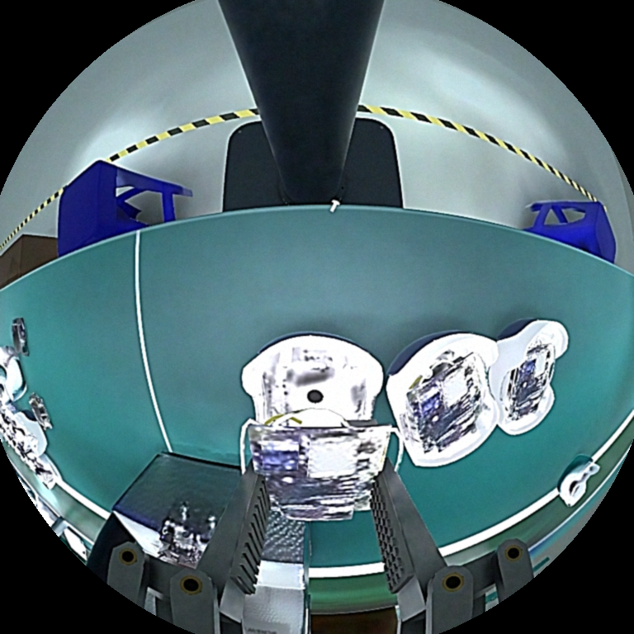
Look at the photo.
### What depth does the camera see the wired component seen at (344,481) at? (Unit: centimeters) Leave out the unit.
7.7

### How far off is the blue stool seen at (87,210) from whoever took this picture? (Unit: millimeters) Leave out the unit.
378

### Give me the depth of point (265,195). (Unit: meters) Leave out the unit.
0.594

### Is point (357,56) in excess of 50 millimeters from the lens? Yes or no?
Yes

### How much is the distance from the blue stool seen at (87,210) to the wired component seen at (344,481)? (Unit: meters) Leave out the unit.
0.802

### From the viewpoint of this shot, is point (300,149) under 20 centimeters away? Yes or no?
No

